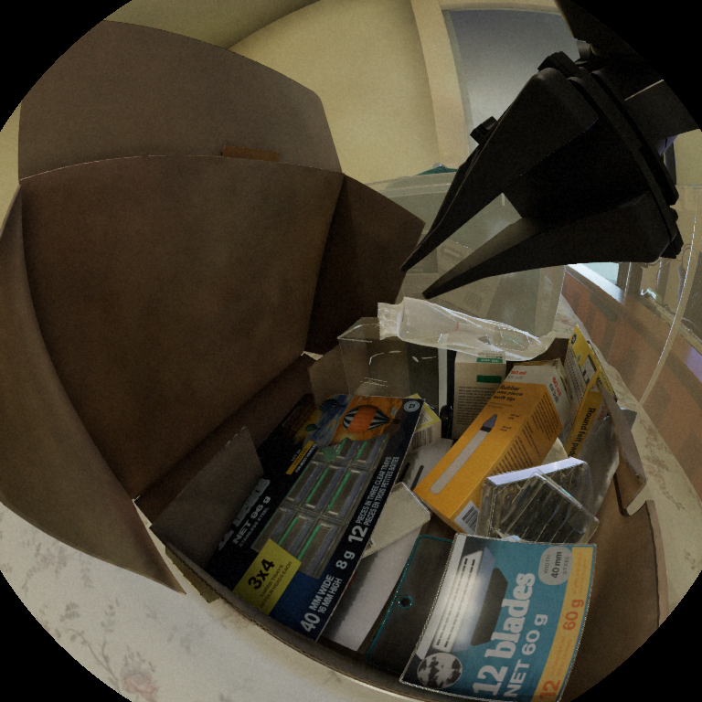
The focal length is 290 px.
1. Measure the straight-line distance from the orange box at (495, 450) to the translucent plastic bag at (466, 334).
0.112 meters.
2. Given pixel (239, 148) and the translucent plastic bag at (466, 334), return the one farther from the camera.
The translucent plastic bag at (466, 334).
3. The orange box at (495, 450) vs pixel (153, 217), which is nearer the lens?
Pixel (153, 217).
